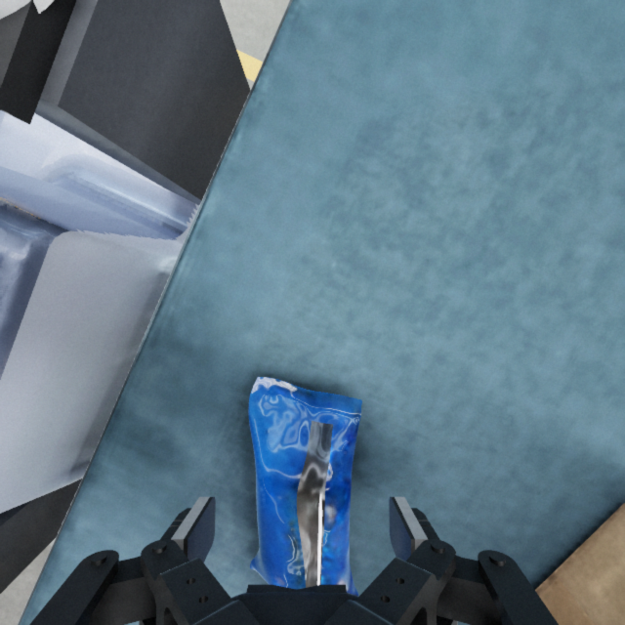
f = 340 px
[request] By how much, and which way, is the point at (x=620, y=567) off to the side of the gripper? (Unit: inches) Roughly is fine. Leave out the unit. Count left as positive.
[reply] -7
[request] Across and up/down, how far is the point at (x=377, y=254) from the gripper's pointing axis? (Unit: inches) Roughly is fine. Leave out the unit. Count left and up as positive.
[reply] (-2, 5)
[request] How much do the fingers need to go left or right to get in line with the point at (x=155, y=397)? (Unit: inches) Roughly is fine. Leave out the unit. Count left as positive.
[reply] 3
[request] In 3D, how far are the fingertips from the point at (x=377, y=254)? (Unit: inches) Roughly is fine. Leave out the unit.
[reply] 5
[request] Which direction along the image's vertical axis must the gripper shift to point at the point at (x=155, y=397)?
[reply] up
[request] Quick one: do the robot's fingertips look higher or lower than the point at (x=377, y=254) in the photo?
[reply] lower
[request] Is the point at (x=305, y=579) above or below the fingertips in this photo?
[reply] below
